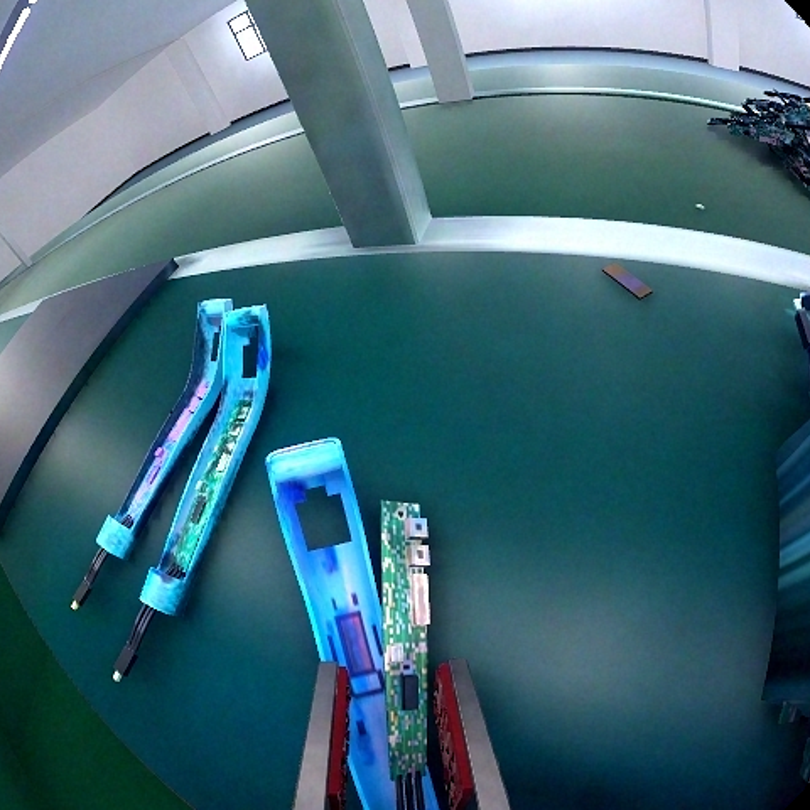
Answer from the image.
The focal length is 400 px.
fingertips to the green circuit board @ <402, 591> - 3.2 centimetres.
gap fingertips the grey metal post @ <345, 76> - 27.1 centimetres.
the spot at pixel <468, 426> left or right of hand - Right.
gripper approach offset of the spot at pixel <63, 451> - 17.9 centimetres.
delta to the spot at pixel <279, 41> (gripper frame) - Left 5.8 centimetres, then up 26.5 centimetres, then forward 11.9 centimetres.
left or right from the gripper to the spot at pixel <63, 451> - Left.
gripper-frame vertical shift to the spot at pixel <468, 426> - Up 5.2 centimetres.
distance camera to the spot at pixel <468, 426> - 16.5 centimetres.
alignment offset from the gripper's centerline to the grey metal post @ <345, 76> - Left 2.0 centimetres, then up 23.9 centimetres.
